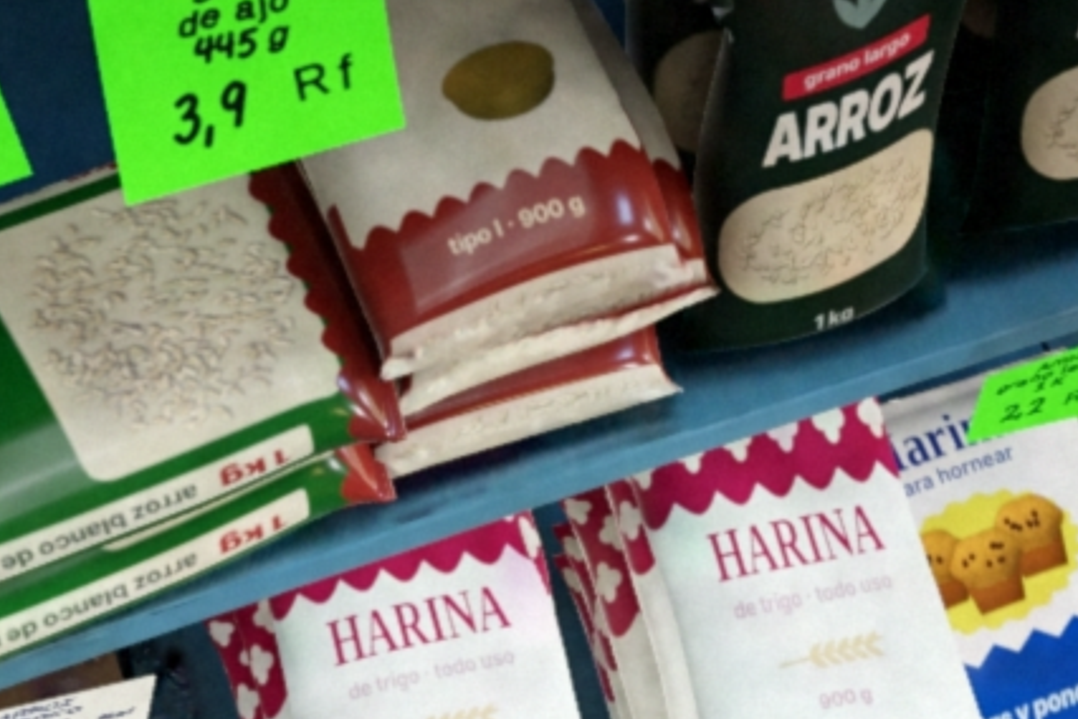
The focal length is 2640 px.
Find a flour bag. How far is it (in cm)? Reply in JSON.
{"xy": [838, 639], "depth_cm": 121.6}
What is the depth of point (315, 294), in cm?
94.0
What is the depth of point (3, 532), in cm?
92.0
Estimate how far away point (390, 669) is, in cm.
121.9
